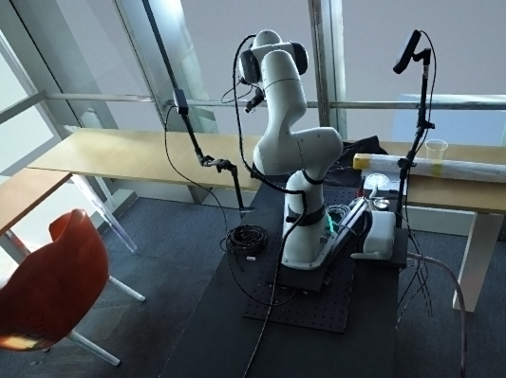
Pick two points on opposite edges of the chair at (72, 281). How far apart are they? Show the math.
Actual size ≈ 60.8 cm
Edge pixels: (64, 337), (83, 209)
Apparent size = √((83 − 64)² + (337 − 209)²) = 129 px
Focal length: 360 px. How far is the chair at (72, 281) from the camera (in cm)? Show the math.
Depth = focal length × actual size ÷ apparent size = 360 × 60.8 ÷ 129 = 169.7 cm
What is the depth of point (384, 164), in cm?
162.3
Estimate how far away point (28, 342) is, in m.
1.558
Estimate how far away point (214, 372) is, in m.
0.961
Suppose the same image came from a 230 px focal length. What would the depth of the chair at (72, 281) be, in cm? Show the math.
Depth = focal length × actual size ÷ apparent size = 230 × 60.8 ÷ 129 = 108.4 cm
